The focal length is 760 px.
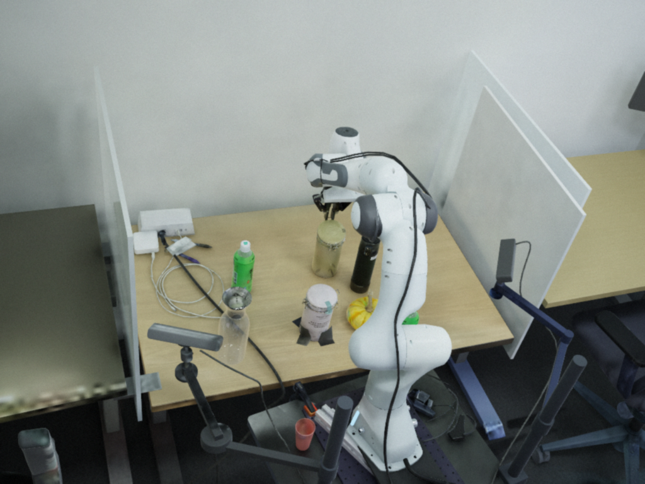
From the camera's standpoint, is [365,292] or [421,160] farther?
[421,160]

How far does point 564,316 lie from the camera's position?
358.6 cm

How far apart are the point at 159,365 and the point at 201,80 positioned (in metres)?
0.897

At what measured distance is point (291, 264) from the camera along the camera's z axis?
2.574 m

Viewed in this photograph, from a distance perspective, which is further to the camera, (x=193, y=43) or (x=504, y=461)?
(x=504, y=461)

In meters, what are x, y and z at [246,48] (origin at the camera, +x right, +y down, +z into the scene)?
(-0.238, -0.606, 2.366)

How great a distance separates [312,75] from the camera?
251.9 cm

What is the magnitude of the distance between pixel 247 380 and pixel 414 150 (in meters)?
1.185

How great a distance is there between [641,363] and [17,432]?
7.222ft

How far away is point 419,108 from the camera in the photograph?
109.08 inches

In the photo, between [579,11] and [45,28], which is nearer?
[45,28]

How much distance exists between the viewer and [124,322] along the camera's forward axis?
2.196 m

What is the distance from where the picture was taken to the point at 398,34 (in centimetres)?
251.2

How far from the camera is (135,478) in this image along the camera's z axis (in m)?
2.707

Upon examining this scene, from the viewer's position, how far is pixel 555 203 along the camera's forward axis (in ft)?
7.315

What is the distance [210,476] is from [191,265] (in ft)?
2.668

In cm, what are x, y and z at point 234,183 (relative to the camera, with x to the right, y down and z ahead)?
(-31.8, -21.3, 273.7)
